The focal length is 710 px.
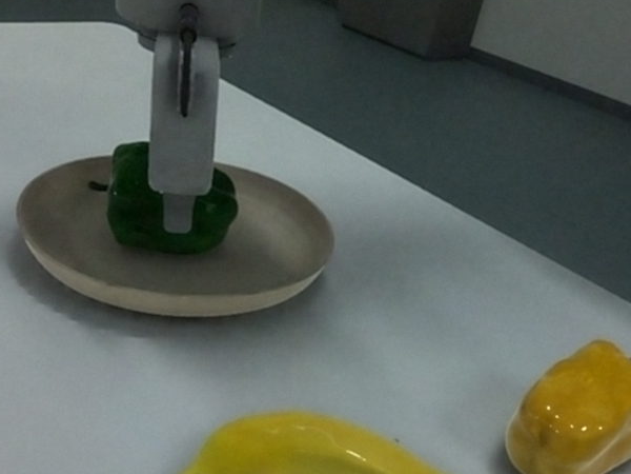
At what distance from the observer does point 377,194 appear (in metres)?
0.700

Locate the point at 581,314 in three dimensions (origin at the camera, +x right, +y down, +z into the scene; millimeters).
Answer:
(205, 62, 560)

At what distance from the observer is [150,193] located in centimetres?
48.4

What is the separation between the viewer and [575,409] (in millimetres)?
364

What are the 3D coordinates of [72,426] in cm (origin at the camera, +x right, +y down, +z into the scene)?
(-12.5, 9.7, 35.0)

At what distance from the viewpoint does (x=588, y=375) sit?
1.263 feet

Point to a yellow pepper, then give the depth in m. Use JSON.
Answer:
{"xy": [613, 401], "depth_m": 0.369}

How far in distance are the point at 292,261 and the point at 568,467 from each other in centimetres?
25.1

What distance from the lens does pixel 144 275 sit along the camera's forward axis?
0.482 metres

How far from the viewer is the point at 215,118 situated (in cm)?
39.6

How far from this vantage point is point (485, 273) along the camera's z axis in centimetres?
59.2

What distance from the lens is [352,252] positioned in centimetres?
58.2
